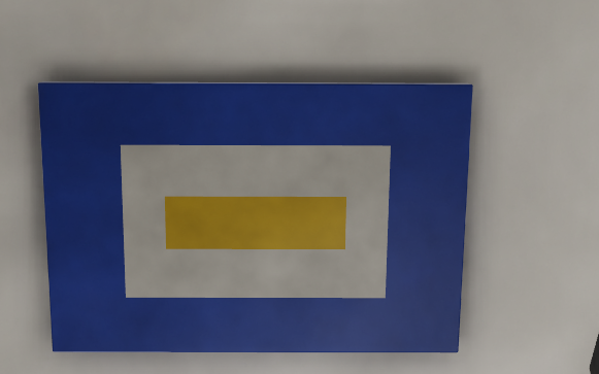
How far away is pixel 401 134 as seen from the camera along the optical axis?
0.424ft

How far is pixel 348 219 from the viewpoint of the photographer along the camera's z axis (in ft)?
0.43

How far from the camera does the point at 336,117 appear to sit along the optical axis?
12.8cm

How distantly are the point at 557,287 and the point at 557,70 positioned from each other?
37 millimetres

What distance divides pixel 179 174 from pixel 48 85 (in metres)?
0.03

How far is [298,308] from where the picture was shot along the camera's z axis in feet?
0.44

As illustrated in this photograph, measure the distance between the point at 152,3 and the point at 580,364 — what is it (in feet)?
0.32

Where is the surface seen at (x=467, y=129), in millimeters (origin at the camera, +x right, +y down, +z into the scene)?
(27, -9, 130)

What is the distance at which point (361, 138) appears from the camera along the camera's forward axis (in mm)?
129

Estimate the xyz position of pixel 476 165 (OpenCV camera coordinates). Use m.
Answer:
(0.030, -0.004, 0.134)

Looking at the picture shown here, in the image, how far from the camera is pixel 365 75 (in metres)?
0.13

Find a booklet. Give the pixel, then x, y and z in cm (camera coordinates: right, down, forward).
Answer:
[361, 235], at (1.0, 0.8, 13.2)

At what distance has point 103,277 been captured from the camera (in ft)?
0.43

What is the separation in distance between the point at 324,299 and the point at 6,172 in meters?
0.06

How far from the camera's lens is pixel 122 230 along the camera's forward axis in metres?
0.13
